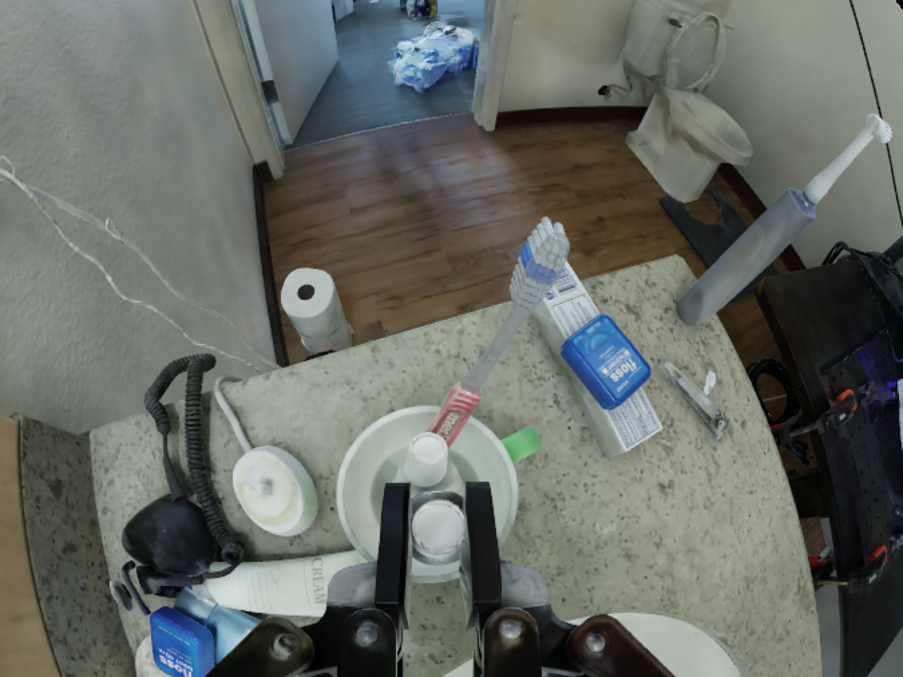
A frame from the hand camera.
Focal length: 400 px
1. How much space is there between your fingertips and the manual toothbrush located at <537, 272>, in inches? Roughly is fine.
It measures 3 inches.
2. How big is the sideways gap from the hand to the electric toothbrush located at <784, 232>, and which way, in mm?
For the electric toothbrush located at <784, 232>: 214 millimetres right.
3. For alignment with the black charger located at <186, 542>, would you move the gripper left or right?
The answer is left.
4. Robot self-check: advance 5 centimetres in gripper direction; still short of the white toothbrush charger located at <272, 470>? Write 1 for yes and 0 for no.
1
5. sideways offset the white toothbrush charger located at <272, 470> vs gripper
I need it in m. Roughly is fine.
Looks like 0.10 metres left.
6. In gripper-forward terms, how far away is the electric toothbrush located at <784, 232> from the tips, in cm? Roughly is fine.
11 centimetres along the approach axis.
